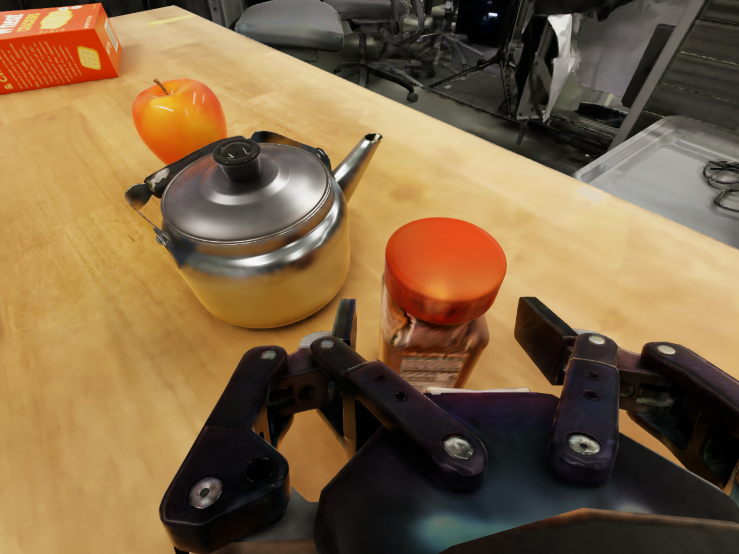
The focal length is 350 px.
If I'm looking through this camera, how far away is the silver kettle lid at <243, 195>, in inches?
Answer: Roughly 7 inches.
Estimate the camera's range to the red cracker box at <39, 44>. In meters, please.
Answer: Roughly 0.45 meters.
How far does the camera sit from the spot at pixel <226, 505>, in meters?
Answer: Roughly 0.06 meters.
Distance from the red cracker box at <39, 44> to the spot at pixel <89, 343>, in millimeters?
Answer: Roughly 480 millimeters.
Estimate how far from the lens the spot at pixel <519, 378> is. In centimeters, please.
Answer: Roughly 20 centimeters.
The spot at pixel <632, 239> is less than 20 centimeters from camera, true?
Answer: Nope.
